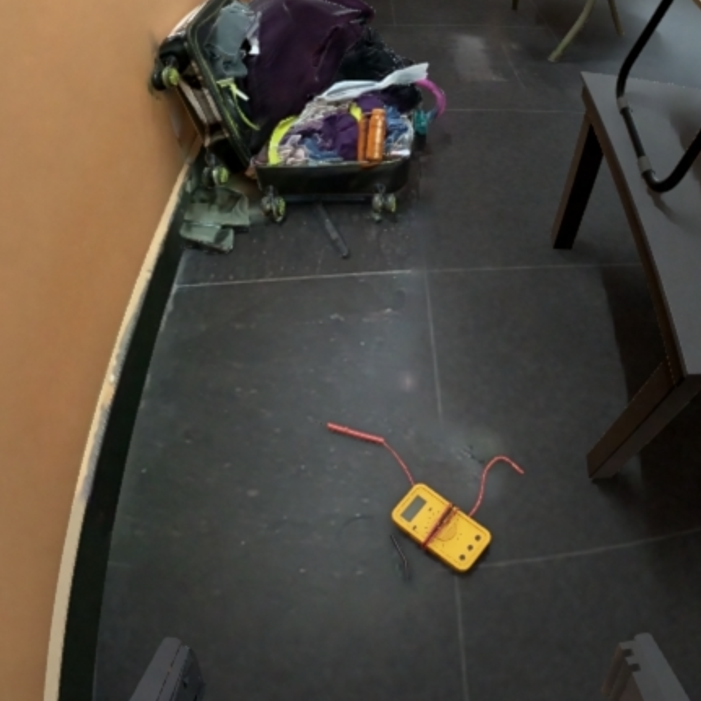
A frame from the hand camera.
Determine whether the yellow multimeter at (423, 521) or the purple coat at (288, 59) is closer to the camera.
The yellow multimeter.

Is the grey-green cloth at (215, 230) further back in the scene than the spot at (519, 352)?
Yes.

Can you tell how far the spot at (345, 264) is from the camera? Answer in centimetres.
113.5 cm.

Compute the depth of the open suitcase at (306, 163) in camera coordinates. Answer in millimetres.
1139 mm.

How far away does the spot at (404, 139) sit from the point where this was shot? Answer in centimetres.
114.4 cm.

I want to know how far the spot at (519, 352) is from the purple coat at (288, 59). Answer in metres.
0.792 m.

